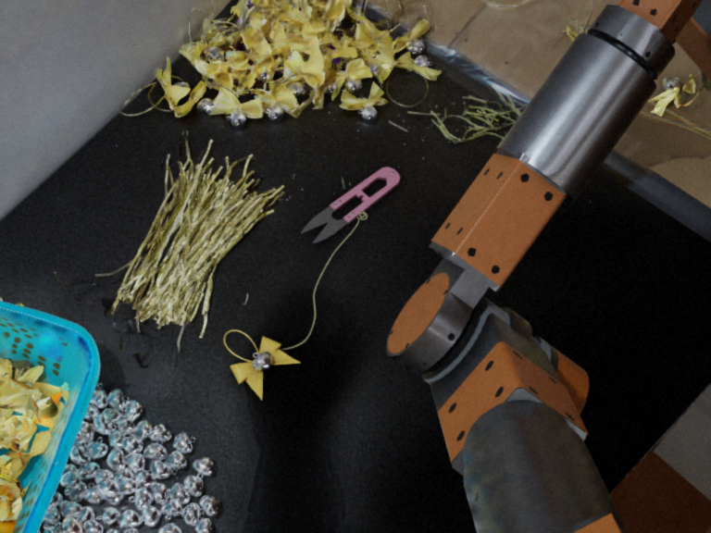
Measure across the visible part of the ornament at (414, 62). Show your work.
True size ≈ 4.2 cm
Edge pixels: (400, 57), (441, 72)
Size in the image = sqrt((441 - 400)^2 + (72 - 57)^2) = 44 px
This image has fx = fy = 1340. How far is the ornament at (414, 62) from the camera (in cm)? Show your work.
Depth = focal length * true size / size in the image = 1340 * 4.2 / 44 = 127.9 cm
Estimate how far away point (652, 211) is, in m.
1.219
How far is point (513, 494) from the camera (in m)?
0.613
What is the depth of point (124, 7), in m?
1.138
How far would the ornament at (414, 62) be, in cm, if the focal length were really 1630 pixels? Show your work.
Depth = focal length * true size / size in the image = 1630 * 4.2 / 44 = 155.6 cm
